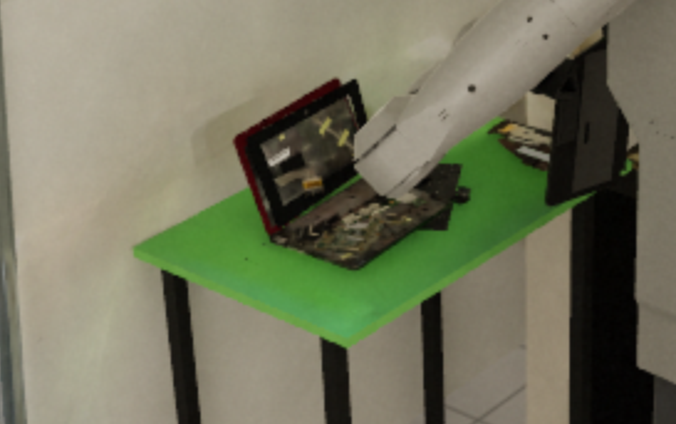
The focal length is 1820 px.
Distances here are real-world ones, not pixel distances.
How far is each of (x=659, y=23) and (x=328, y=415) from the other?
85.8 cm

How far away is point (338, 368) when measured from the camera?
113.90 inches

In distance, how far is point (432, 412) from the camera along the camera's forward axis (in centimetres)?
383.7

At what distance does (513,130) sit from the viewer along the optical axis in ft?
11.140

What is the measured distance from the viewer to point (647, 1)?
253.4cm

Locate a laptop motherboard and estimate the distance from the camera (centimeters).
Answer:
(330, 241), 304.7 centimeters

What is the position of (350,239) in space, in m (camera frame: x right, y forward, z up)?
(0.021, 3.042, -0.046)

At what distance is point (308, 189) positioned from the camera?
3.093 m

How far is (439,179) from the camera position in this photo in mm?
3246

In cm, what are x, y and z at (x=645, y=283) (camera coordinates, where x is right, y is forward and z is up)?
(46.1, 273.6, -10.8)

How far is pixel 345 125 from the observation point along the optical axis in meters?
3.180

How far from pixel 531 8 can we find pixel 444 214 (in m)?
0.849

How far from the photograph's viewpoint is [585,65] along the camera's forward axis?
2.958 m
